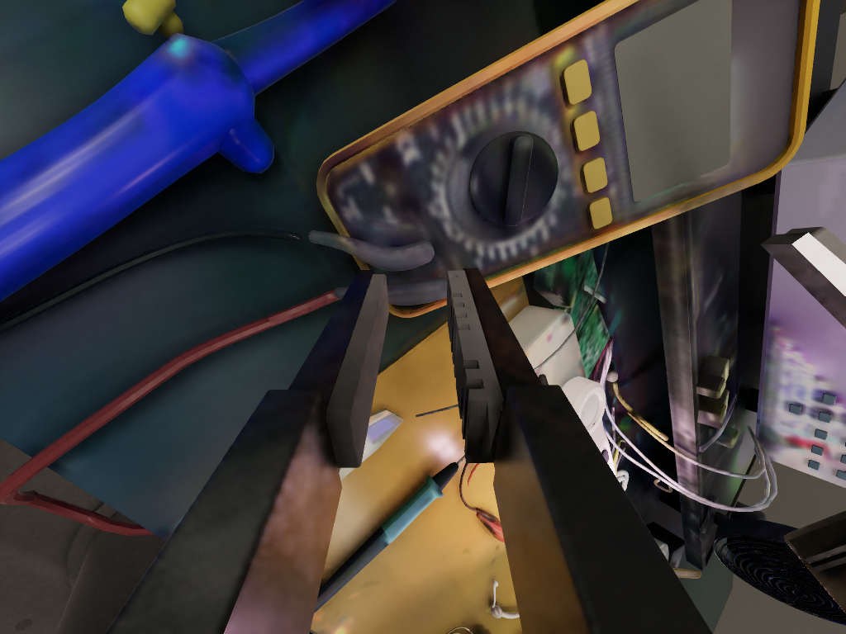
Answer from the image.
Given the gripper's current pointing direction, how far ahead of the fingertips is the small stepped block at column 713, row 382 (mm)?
Looks like 122 millimetres.

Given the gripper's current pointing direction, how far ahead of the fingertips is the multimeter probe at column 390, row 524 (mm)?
Looks like 40 millimetres.

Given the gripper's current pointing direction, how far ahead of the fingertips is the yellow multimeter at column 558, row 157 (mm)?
Looks like 73 millimetres.

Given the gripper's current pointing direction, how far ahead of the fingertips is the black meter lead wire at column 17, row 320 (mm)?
Looks like 22 millimetres.

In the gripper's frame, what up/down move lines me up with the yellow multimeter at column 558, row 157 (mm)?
It's 25 millimetres up in the gripper's frame.

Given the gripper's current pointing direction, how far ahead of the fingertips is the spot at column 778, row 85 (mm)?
Looks like 71 millimetres.

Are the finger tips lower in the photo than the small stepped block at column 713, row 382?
No.

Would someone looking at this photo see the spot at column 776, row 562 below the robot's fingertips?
Yes.

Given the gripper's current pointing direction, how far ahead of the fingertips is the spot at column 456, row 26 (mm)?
Looks like 170 millimetres.

